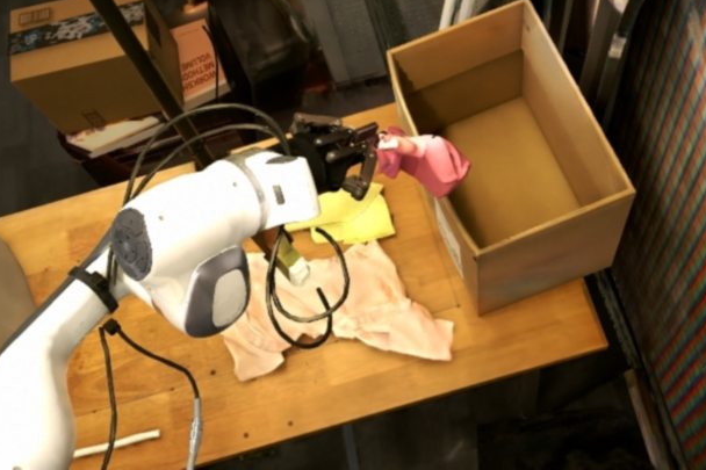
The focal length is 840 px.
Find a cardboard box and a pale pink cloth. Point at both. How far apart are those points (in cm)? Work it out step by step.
Cardboard box: pixel (461, 88), depth ≈ 158.6 cm
Pale pink cloth: pixel (383, 304), depth ≈ 150.8 cm
Offset across the image ≈ 42.1 cm
Depth offset = 158.6 - 150.8 = 7.8 cm
Total distance = √(offset across the image² + depth offset²) = √(42.1² + 7.8²) = 42.8 cm
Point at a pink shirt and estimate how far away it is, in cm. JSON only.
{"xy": [424, 161], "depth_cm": 109.5}
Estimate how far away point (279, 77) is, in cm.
287.0
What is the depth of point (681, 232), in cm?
170.4
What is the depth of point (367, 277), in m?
1.527
